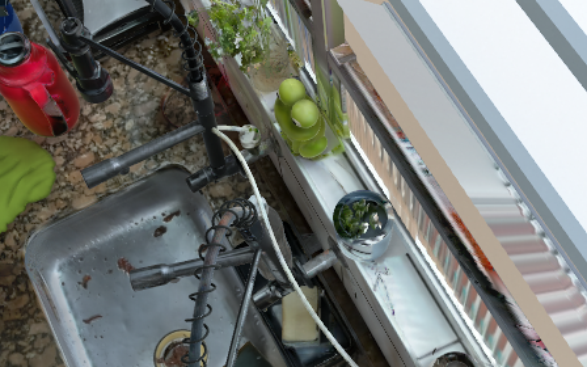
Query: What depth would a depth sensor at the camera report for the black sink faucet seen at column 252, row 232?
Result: about 3.4 ft
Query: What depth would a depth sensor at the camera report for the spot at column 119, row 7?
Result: about 5.3 ft
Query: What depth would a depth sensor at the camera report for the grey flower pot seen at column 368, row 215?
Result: about 3.8 ft
